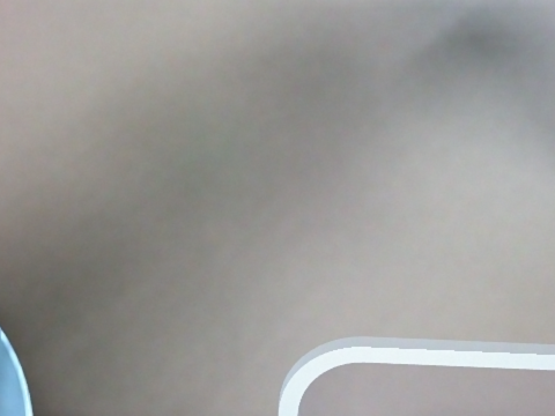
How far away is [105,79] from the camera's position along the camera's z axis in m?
0.408

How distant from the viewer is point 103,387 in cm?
28.1

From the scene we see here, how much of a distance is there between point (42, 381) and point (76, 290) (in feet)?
0.129

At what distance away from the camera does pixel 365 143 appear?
377mm

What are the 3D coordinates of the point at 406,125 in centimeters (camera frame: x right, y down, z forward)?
(5.7, -3.6, 38.8)

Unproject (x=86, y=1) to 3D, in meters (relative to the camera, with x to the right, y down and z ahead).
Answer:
(-0.098, -0.106, 0.460)

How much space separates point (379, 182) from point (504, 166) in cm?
5.5

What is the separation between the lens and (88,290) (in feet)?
1.023

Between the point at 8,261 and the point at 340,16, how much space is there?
0.220 metres

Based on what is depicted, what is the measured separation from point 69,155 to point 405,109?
147 millimetres

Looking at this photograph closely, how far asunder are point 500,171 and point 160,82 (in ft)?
0.518

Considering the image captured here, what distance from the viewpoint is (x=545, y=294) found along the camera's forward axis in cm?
31.5

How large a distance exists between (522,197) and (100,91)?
190 mm

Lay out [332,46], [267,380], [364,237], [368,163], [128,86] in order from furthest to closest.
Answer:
[332,46] > [128,86] > [368,163] > [364,237] > [267,380]

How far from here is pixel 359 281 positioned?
12.50 inches

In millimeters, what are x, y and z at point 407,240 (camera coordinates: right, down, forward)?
(49, 12, 334)

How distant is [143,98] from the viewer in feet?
1.305

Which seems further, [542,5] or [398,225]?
[542,5]

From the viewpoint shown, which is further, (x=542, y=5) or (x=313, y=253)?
(x=542, y=5)

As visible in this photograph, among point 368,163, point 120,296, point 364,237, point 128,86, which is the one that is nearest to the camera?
point 120,296

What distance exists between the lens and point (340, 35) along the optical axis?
442mm

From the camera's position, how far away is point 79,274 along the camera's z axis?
31.7cm
